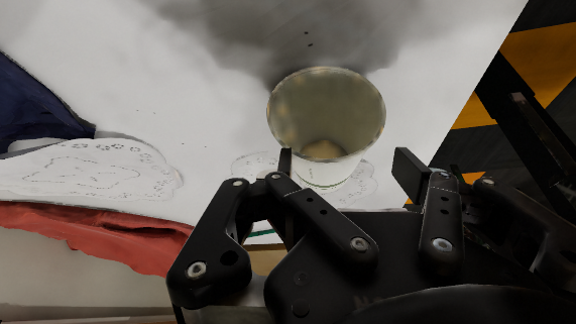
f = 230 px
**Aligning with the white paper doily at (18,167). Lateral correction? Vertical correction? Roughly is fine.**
left by 35 centimetres, down by 5 centimetres

